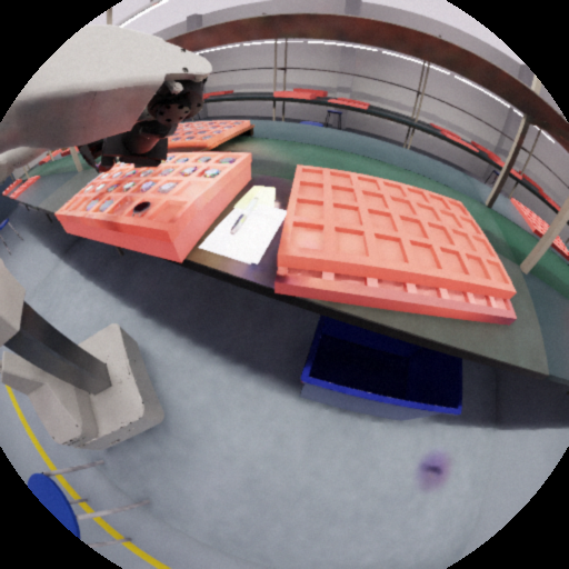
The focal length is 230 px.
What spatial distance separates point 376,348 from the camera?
110.4 cm

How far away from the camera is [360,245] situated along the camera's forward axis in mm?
382

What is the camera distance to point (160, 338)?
110.3 centimetres

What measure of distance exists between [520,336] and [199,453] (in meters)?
1.221

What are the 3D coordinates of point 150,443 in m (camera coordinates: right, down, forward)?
(-0.638, 0.760, 0.750)

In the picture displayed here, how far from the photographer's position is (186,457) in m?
0.741

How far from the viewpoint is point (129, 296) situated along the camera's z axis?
126.0 cm

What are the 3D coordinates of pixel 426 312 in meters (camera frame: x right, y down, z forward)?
(0.251, 0.050, 0.343)

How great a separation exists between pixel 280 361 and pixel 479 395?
1.263 metres

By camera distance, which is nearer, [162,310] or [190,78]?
[190,78]

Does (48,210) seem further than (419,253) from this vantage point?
Yes

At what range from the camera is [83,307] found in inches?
46.23

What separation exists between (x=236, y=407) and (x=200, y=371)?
0.831ft

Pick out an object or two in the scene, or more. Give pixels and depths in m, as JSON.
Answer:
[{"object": "white paper sheets", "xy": [235, 246], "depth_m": 0.429}, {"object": "salmon-red tray", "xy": [367, 245], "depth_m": 0.366}, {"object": "salmon pink tray", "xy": [187, 202], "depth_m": 0.386}]

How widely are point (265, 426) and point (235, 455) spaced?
0.197 metres

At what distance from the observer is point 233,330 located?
1.164 metres

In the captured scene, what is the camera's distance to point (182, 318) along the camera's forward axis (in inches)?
46.86

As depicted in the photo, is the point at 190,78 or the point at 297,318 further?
the point at 297,318
